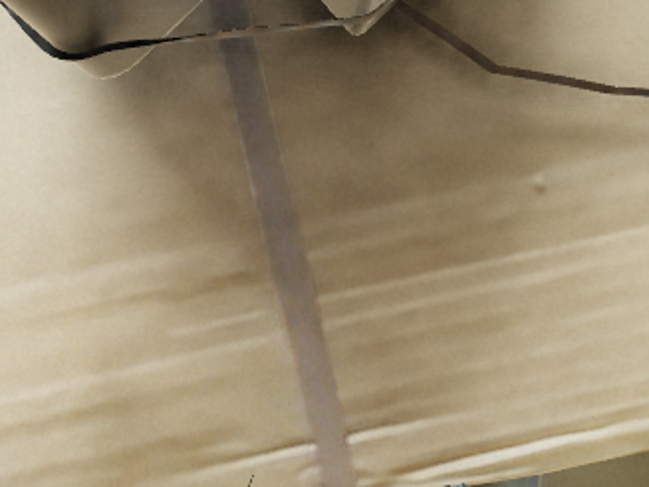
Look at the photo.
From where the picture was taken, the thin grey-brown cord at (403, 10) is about 174 millimetres away.
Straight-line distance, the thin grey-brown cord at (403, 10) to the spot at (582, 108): 53 millimetres.
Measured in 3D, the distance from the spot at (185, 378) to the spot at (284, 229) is 48 millimetres.
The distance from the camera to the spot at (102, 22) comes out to 137 millimetres.
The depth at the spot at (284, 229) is 175 millimetres.
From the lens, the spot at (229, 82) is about 176 millimetres away.
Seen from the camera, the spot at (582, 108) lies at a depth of 179 millimetres.
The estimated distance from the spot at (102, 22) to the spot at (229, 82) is 44 millimetres.
